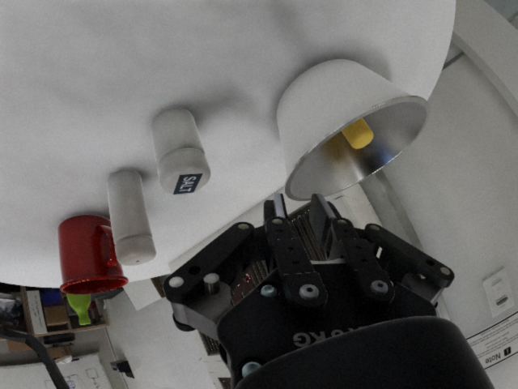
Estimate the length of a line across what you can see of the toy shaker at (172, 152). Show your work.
True size ≈ 3.5 cm
Endpoints: (154, 157), (202, 145)
Size in the image = √((202 - 154)² + (157 - 145)²) = 49 px
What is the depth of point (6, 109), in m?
0.09
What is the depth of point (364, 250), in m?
0.10
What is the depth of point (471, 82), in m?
0.43
